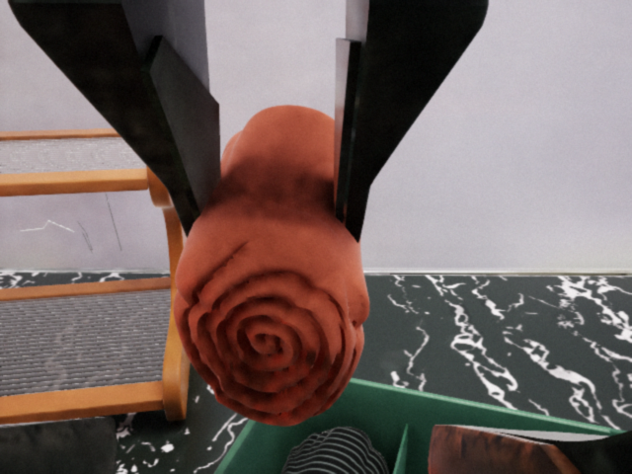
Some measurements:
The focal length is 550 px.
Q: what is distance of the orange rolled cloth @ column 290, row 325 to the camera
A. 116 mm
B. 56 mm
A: A.
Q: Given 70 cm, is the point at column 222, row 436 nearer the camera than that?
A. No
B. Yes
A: B.
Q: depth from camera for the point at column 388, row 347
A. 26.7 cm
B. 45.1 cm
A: B.
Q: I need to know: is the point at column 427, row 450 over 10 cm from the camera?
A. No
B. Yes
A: B.
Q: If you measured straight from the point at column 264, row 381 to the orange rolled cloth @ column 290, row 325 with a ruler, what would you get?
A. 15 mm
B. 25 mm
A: B.
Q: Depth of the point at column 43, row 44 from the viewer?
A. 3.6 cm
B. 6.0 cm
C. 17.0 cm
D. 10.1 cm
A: D.
